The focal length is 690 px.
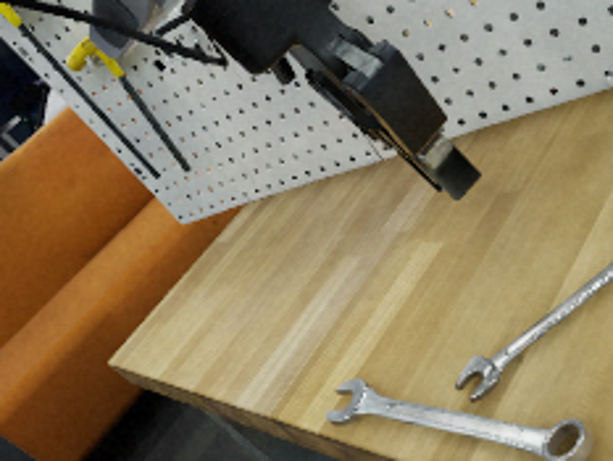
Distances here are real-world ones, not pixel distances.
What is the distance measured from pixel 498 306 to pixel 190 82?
19.86 inches

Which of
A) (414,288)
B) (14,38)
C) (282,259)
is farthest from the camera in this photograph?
(14,38)

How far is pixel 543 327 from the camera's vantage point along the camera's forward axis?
0.393 m

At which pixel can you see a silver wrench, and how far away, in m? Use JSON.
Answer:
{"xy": [572, 304], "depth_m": 0.391}

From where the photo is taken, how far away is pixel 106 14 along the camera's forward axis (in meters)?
0.373

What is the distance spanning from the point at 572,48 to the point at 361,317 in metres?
0.278

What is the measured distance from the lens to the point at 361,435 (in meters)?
0.439

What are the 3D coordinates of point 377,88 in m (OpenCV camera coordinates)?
(0.034, -0.066, 0.318)

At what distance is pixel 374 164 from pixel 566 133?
252 millimetres

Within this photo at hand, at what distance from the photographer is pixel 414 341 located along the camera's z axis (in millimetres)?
476

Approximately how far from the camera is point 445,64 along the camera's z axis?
2.025 ft

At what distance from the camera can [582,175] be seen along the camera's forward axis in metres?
0.488

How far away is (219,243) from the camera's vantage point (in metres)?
0.890

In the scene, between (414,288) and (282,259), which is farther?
(282,259)

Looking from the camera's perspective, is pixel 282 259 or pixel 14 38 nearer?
pixel 282 259

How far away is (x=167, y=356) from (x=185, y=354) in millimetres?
34

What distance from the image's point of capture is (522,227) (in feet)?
1.607

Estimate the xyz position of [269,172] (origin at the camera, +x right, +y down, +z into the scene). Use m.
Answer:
(-0.042, -0.071, 0.860)
